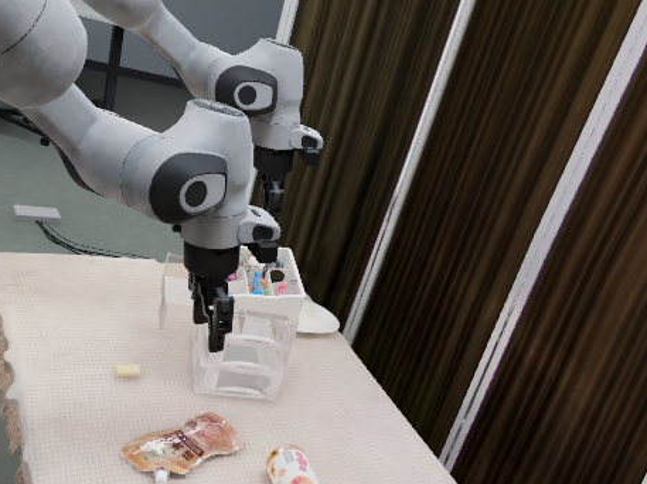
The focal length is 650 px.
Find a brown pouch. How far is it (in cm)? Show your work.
Position in the image: (191, 435)
Endpoints: (135, 465), (233, 427)
Size in pixels = sqrt((233 - 135)^2 + (465 - 427)^2) = 105 px
Physical size ≈ 18.4 cm
Distance from the camera = focal length * physical size / size in pixels = 650 * 18.4 / 105 = 113.9 cm
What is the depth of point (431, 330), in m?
1.863
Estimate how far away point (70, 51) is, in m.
0.551
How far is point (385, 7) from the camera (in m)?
1.679
